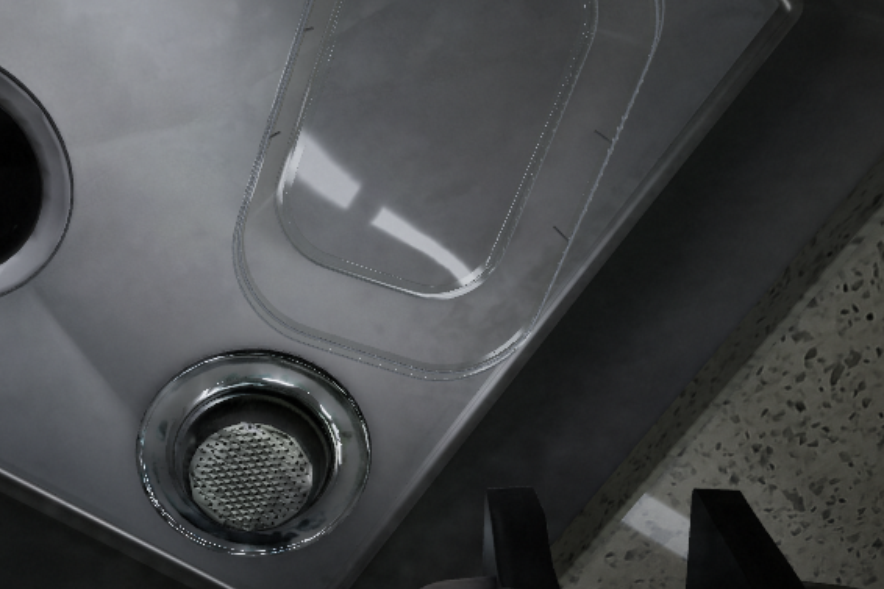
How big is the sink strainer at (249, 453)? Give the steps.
True size ≈ 11.3 cm
Edge pixels: (135, 453), (371, 453)
Size in the image = 371 - 135 = 236 px
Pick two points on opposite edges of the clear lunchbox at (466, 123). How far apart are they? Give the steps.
True size ≈ 13.0 cm
Edge pixels: (285, 63), (604, 169)
Size in the image = √((604 - 285)² + (169 - 63)²) = 336 px
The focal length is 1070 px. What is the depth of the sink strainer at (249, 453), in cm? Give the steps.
Distance = focal length × true size / size in the image = 1070 × 11.3 / 236 = 51.2 cm
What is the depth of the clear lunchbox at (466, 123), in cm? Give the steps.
Distance = focal length × true size / size in the image = 1070 × 13.0 / 336 = 41.4 cm
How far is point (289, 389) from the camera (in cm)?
50.6
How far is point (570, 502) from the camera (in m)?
0.397
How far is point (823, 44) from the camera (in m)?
0.417
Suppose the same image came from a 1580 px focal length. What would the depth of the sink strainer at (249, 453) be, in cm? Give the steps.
Distance = focal length × true size / size in the image = 1580 × 11.3 / 236 = 75.7 cm
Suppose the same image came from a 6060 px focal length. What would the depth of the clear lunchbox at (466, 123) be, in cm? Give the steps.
Distance = focal length × true size / size in the image = 6060 × 13.0 / 336 = 234.5 cm
